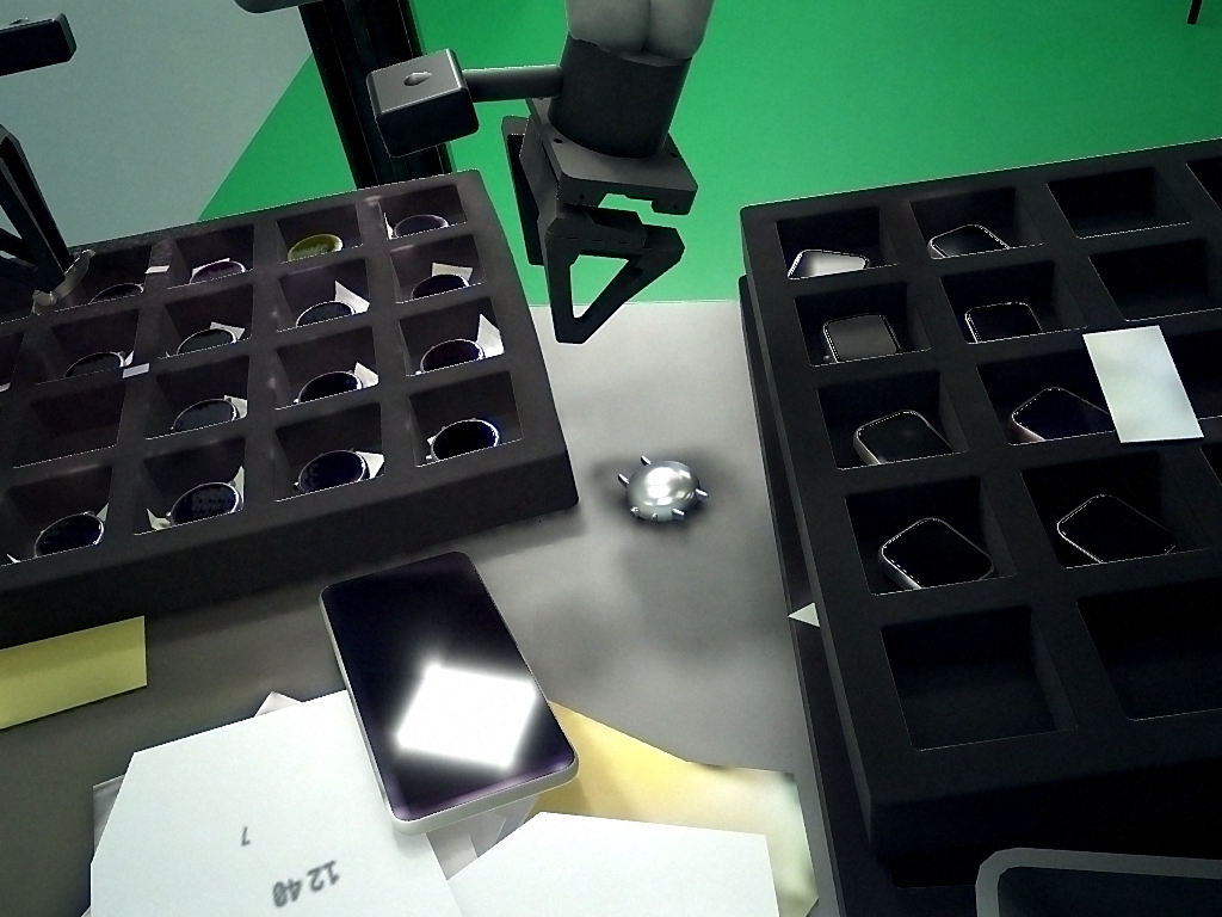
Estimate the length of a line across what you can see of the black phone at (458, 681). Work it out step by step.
True size ≈ 8.1 cm
Edges: (355, 716), (526, 659)
Size in pixels = √((526 - 355)² + (716 - 659)²) = 180 px
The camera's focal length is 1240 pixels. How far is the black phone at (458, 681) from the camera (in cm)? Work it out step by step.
Distance = focal length · true size / size in pixels = 1240 · 8.1 / 180 = 55.8 cm
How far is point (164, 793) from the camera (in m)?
0.549
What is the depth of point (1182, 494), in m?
0.524
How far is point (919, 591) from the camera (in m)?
0.506
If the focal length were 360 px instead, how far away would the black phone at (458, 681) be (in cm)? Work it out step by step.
Distance = focal length · true size / size in pixels = 360 · 8.1 / 180 = 16.2 cm
